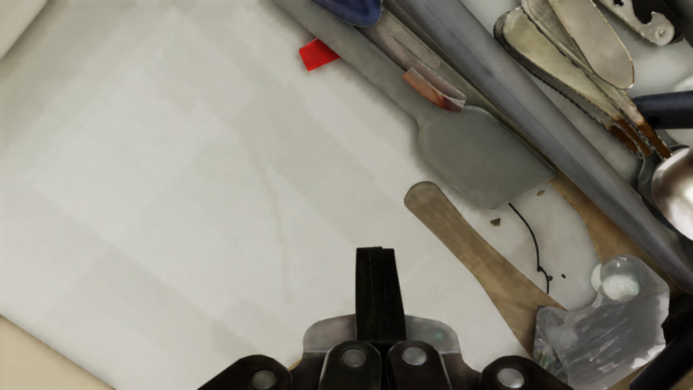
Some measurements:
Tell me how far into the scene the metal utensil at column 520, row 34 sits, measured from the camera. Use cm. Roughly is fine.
39 cm.
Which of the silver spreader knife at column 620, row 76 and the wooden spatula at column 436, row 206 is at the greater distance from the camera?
The wooden spatula.
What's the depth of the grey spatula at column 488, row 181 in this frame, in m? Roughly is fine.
0.44 m.
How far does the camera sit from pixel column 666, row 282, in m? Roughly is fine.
0.49 m.
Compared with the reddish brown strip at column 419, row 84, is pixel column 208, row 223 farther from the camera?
Yes.
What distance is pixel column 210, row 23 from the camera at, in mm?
399 mm.
